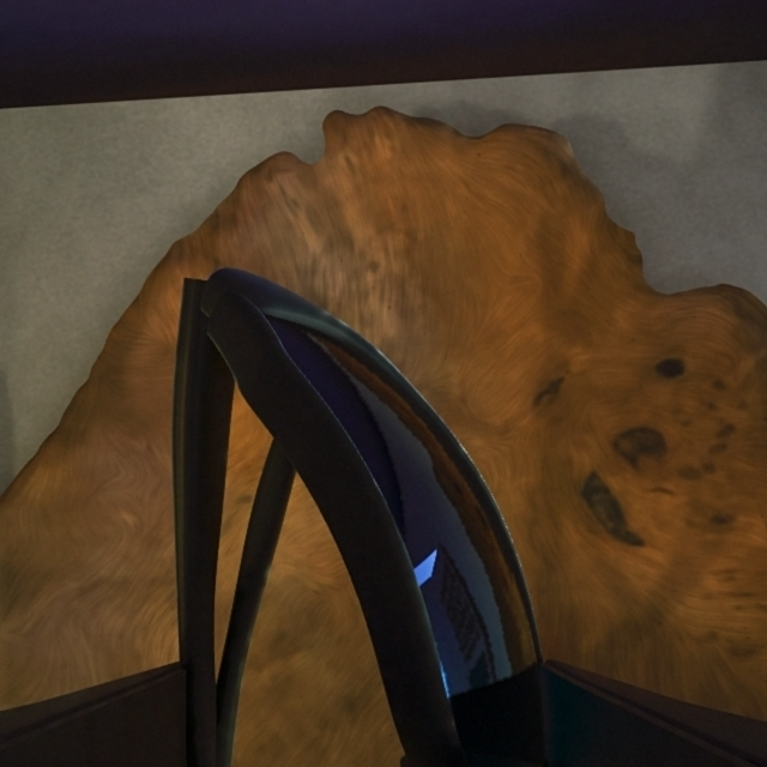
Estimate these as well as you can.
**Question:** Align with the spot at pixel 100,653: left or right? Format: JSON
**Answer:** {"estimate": "left"}

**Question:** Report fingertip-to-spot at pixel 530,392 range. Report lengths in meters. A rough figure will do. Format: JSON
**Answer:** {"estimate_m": 0.13}

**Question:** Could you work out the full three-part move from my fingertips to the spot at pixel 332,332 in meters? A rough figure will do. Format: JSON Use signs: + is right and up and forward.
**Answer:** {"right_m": 0.00, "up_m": 0.05, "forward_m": 0.01}

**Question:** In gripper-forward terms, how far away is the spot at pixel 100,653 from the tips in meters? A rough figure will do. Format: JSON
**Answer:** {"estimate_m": 0.09}

